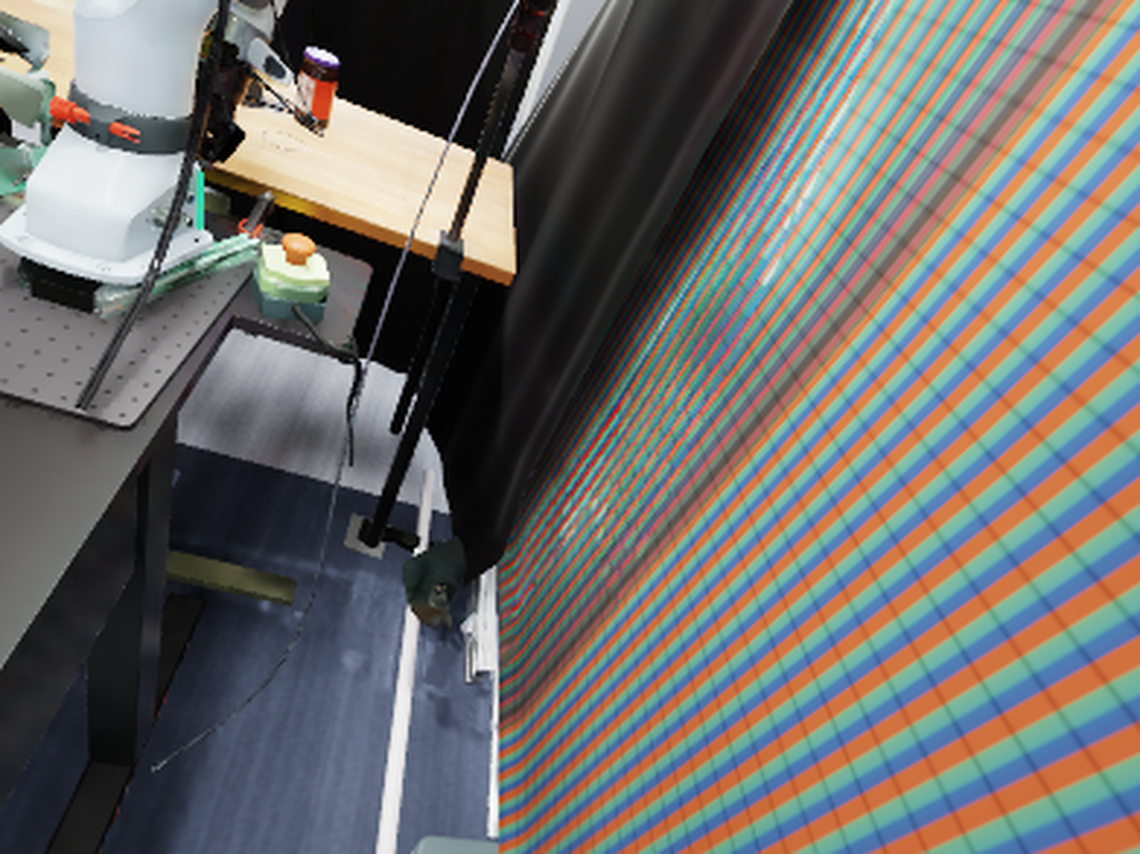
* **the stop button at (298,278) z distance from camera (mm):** 818
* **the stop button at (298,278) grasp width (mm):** 90
